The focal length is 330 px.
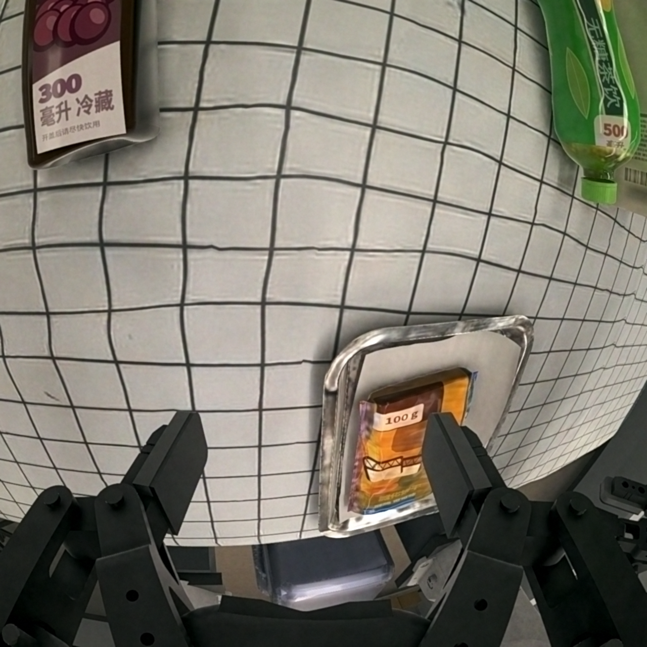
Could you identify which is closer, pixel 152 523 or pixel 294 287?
pixel 152 523

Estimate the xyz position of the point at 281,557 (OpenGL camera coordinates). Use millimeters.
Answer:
(-66, -371, -429)

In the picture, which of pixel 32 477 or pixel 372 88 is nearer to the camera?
pixel 372 88

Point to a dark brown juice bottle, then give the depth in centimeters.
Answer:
(88, 93), 7.8 centimeters

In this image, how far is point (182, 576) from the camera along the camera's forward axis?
32.2cm

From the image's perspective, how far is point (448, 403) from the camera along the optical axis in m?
0.23

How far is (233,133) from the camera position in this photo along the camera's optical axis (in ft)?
0.47

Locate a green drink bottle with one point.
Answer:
(591, 103)

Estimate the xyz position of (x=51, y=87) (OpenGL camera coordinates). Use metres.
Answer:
(-0.104, 0.090, -0.071)

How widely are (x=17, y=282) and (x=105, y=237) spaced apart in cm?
7.2

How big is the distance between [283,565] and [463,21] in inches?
25.69

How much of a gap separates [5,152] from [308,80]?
0.18 metres

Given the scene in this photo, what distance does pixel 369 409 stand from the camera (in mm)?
221

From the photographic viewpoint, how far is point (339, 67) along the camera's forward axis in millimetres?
137

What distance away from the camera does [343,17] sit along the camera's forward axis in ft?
0.40

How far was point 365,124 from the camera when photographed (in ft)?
0.51

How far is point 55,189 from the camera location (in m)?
0.13

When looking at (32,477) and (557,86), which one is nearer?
(557,86)

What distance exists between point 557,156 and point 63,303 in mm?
360
